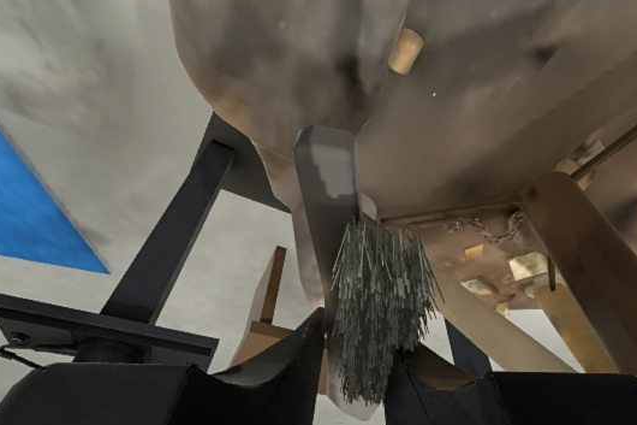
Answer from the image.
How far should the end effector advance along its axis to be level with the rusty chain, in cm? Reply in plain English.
Estimated 11.5 centimetres.

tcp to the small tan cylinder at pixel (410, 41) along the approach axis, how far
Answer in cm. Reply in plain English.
Roughly 10.6 centimetres ahead of the tips.

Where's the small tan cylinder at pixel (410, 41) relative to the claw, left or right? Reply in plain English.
Right, no doubt.

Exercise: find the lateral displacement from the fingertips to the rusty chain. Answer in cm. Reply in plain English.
My estimate is 10.7 centimetres right.

